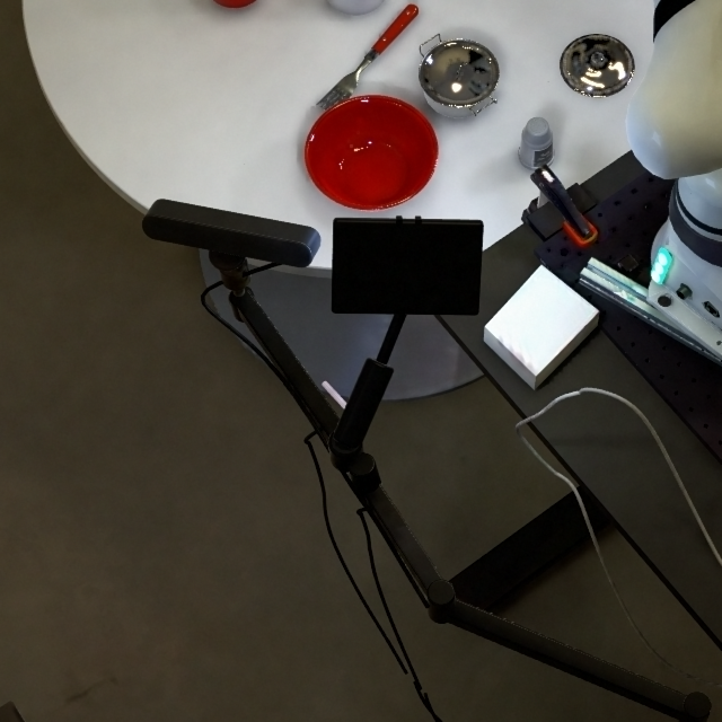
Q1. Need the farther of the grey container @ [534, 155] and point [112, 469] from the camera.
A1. point [112, 469]

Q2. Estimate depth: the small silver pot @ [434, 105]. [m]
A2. ~2.83 m

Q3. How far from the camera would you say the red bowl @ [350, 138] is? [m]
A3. ~2.82 m

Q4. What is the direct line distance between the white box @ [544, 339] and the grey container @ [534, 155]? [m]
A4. ~0.33 m

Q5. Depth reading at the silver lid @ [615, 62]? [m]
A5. ~2.85 m

